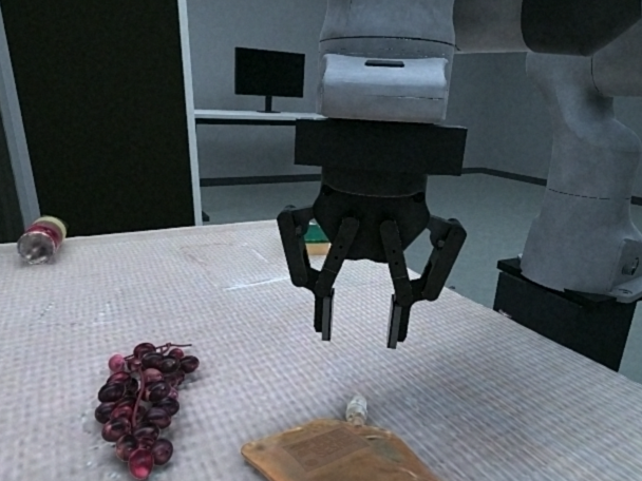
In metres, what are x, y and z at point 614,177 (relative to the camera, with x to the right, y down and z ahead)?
(0.400, -0.087, 0.629)

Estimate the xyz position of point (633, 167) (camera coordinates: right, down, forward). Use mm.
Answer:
(427, -101, 631)

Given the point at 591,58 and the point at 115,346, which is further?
the point at 591,58

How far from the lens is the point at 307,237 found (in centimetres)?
77.9

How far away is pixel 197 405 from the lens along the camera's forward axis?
39.3 centimetres

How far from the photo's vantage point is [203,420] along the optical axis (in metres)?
0.377

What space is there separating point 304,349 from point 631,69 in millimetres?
534

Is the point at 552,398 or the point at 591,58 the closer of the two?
the point at 552,398

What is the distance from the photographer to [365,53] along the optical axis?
26.1cm

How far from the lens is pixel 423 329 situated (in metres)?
0.552

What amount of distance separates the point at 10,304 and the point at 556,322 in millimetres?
741

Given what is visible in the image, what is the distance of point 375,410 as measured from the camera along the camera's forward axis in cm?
40.4

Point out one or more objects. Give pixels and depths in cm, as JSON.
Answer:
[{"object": "red can", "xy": [30, 247], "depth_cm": 65.8}]

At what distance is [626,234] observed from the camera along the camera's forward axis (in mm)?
661

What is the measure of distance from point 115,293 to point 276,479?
0.379 metres

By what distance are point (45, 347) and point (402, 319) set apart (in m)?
0.368

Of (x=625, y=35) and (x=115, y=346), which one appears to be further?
(x=625, y=35)

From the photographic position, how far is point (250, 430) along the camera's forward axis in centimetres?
36.9
